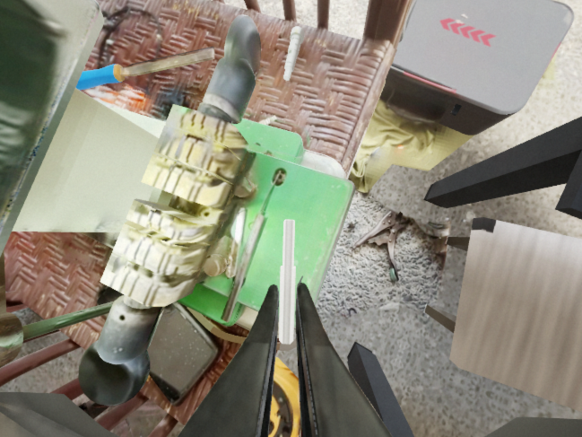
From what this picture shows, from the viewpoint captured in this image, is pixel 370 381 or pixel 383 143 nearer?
pixel 370 381

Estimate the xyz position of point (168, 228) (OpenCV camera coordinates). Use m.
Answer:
(-0.060, 0.004, 0.095)

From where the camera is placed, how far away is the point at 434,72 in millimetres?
458

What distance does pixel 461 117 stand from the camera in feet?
1.634

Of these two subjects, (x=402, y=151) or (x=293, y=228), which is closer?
(x=293, y=228)

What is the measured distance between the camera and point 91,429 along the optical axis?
0.42 inches

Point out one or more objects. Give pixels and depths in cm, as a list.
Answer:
- thin metal rod (253, 247): 14.1 cm
- white stepped cylinder (295, 39): 23.0 cm
- blue handled file (88, 76): 26.4 cm
- white stepped rod (285, 269): 10.2 cm

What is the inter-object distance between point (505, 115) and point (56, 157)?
713 mm

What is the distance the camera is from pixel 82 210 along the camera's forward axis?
0.154m

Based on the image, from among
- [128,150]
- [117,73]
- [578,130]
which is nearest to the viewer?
[128,150]

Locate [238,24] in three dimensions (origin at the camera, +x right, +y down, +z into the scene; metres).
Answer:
(-0.027, -0.098, 0.096)

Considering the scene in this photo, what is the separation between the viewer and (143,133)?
17.9cm

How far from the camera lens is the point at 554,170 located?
268mm

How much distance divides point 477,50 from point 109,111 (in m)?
0.695

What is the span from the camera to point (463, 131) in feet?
1.754

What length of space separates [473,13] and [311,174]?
0.671 m

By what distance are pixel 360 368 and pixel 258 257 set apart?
1.497 ft

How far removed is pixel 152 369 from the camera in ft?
0.751
